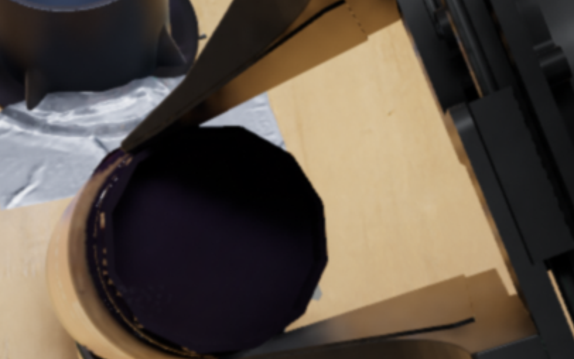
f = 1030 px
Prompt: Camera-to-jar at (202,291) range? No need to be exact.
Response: 27 cm

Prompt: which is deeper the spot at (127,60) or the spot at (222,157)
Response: The spot at (127,60)

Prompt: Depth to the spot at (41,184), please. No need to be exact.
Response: 44 cm

